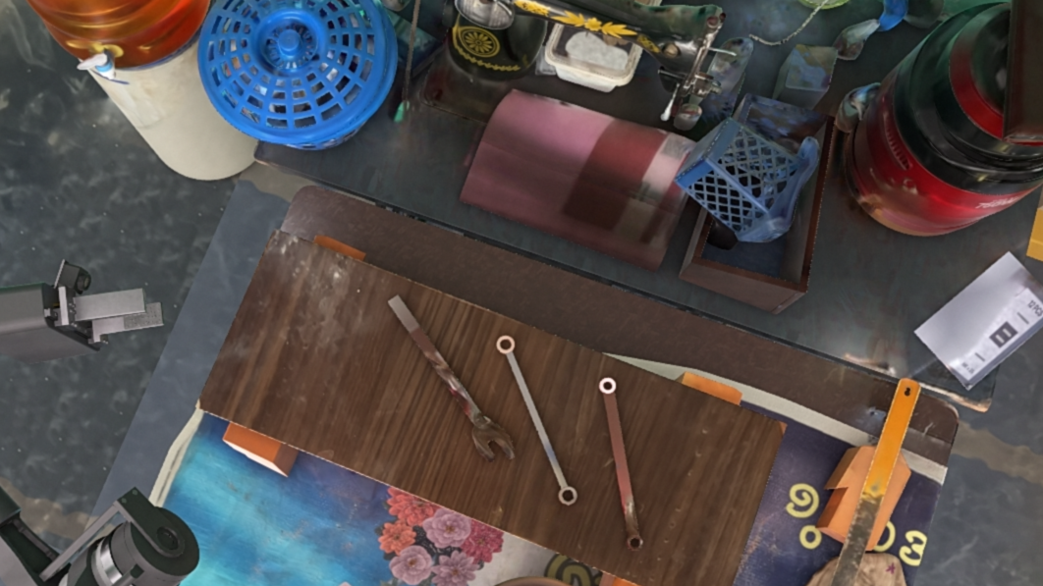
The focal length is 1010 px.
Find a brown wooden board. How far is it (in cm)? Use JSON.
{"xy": [332, 322], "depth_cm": 108.5}
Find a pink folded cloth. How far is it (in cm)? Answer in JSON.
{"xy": [524, 153], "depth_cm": 121.2}
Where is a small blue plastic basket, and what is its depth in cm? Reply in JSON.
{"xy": [713, 144], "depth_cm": 106.8}
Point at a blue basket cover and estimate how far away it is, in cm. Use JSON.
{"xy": [294, 46], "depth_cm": 112.7}
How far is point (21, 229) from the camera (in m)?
2.085
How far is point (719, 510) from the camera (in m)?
1.039
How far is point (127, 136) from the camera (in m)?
2.105
